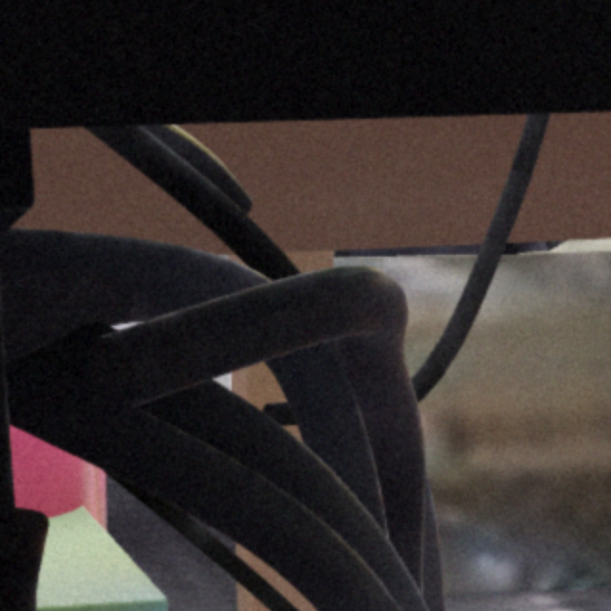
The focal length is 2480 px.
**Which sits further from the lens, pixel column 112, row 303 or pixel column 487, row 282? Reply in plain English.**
Pixel column 487, row 282, I'd say.

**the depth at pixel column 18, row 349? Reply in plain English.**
Roughly 31.2 centimetres.

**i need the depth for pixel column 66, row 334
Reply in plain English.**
The camera is 31.9 centimetres from pixel column 66, row 334.

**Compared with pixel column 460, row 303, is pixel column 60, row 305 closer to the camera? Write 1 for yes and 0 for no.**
1

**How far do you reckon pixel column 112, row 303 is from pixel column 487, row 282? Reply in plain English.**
approx 9.5 centimetres

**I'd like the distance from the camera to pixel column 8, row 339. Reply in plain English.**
Estimated at 31.0 centimetres.

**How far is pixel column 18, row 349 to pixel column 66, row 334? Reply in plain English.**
It's about 0.9 centimetres.

